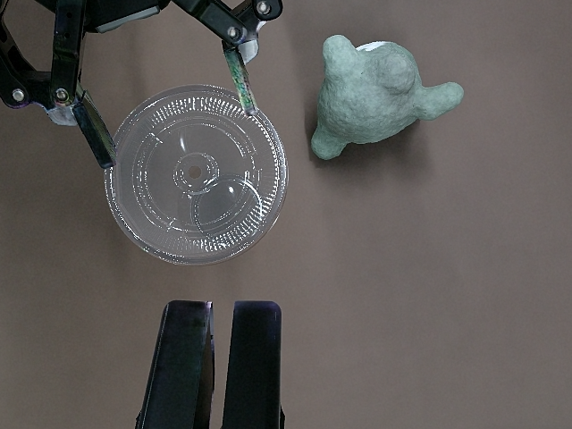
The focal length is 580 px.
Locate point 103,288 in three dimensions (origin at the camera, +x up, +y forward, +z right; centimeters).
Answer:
(-5.8, 45.1, -14.3)

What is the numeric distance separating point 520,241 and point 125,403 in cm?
32.6

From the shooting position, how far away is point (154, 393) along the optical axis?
76mm

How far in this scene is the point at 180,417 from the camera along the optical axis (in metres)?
0.073

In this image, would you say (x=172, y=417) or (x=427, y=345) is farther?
(x=427, y=345)

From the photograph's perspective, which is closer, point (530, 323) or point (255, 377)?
point (255, 377)

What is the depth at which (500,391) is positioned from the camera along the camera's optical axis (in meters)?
0.430

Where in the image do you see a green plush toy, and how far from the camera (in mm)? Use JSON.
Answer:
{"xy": [377, 81], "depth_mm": 378}

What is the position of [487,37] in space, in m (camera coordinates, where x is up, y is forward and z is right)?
(0.144, 0.470, 0.163)

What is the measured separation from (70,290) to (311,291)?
0.621 feet

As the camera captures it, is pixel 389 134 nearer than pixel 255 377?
No

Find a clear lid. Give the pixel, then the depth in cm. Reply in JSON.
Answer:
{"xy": [150, 218], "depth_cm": 31.0}

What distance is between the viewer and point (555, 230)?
1.461 feet

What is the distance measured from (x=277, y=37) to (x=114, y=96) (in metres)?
0.143

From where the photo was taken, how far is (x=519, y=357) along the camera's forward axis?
433mm

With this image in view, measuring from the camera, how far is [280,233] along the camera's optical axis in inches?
17.81

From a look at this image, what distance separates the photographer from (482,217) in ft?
1.472

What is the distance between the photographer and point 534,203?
17.68 inches

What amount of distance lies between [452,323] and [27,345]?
32.8cm
